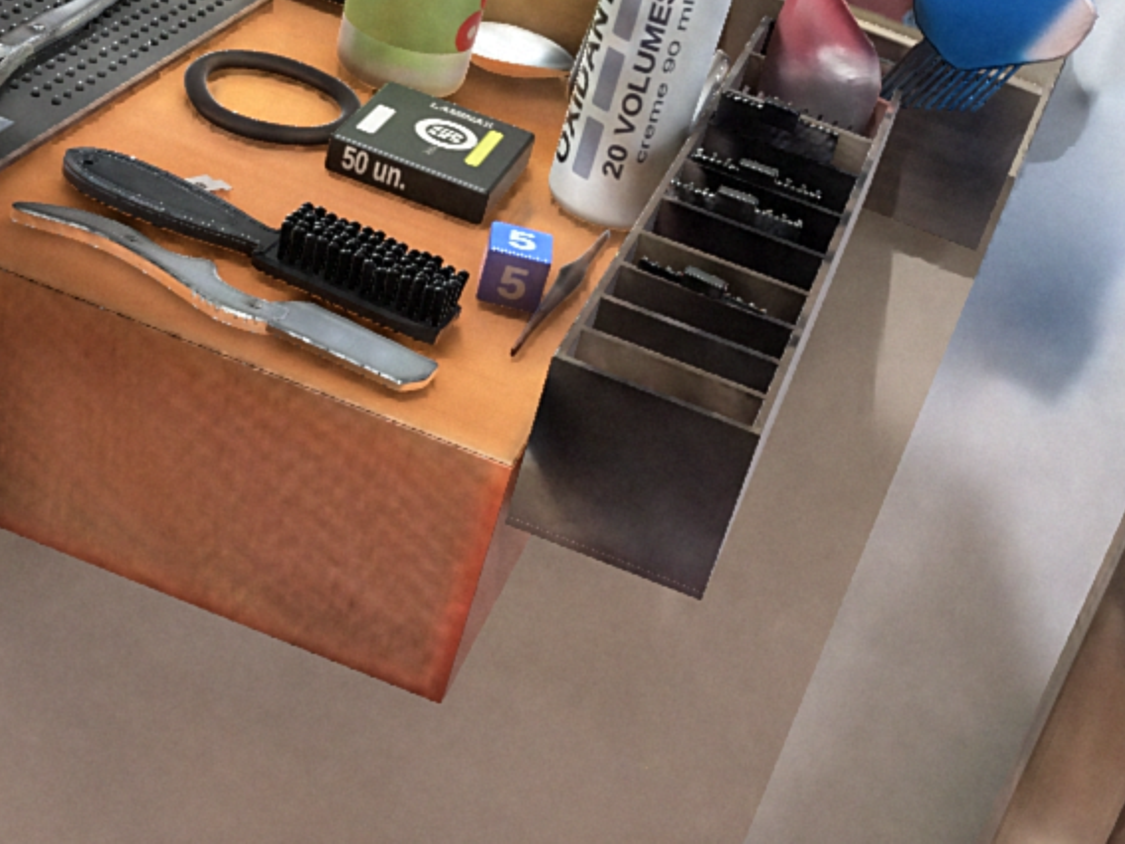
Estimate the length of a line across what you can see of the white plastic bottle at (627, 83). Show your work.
Physical span ≈ 4.4 cm
Endpoints: (580, 69), (697, 106)
Span in pixels = √((697 - 580)² + (106 - 69)²) = 123 px
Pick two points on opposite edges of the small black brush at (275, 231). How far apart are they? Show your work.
Physical span ≈ 14.2 cm
Endpoints: (77, 146), (460, 312)
Span in pixels = √((460 - 77)² + (312 - 146)²) = 417 px
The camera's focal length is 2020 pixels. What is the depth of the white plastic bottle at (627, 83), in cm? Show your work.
Distance = focal length · physical span / span in pixels = 2020 · 4.4 / 123 = 72.3 cm
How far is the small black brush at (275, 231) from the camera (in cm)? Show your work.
Distance = focal length · physical span / span in pixels = 2020 · 14.2 / 417 = 68.8 cm
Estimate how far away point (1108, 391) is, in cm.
88.5
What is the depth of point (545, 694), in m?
1.027
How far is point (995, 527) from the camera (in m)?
0.926
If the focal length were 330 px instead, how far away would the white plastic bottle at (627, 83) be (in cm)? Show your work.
Distance = focal length · physical span / span in pixels = 330 · 4.4 / 123 = 11.8 cm
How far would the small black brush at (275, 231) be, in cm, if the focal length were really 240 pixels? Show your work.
Distance = focal length · physical span / span in pixels = 240 · 14.2 / 417 = 8.2 cm
